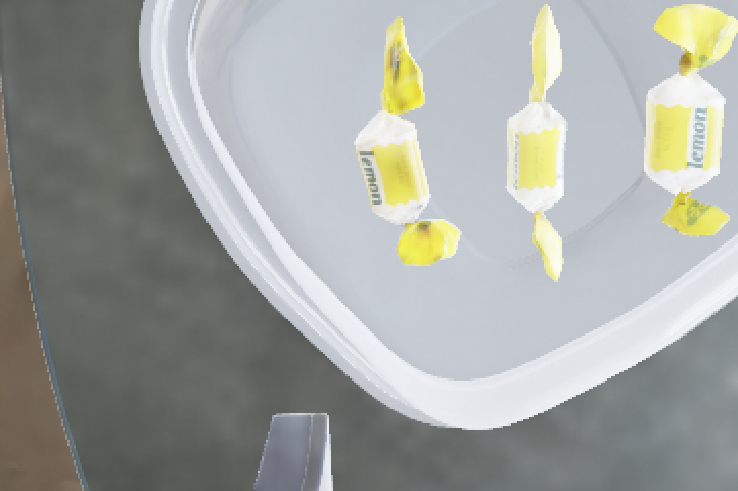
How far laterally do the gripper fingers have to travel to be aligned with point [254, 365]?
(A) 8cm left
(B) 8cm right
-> A
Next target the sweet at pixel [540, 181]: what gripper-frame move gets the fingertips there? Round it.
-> 0cm left; 1cm up; 11cm forward.
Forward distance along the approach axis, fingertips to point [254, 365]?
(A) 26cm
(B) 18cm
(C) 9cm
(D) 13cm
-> B
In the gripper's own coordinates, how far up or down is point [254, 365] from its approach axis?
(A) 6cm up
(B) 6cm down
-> B
